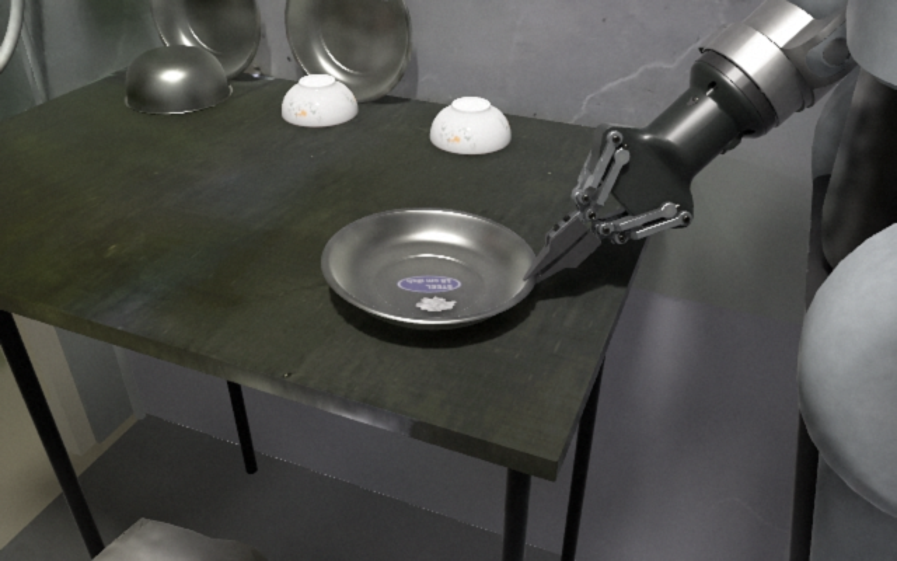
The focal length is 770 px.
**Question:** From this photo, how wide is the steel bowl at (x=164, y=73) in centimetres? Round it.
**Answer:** 11 centimeters.

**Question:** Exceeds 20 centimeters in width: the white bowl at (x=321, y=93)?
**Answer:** No.

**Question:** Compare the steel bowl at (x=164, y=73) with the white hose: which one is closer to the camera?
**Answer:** The steel bowl.

